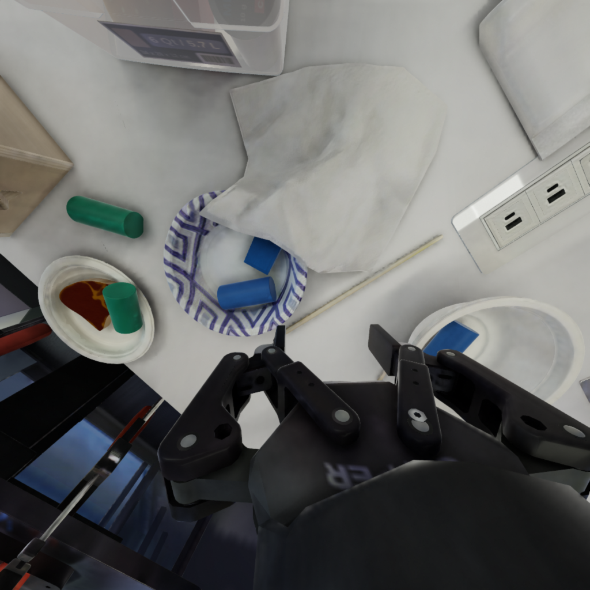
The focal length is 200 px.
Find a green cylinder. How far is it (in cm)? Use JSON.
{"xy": [119, 222], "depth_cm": 20.8}
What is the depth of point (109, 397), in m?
1.401
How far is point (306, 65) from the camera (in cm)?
17.6
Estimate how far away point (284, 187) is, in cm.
17.5
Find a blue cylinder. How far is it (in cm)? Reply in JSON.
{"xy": [228, 294], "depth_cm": 22.1}
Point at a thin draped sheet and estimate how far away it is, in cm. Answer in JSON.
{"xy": [333, 139], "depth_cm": 17.7}
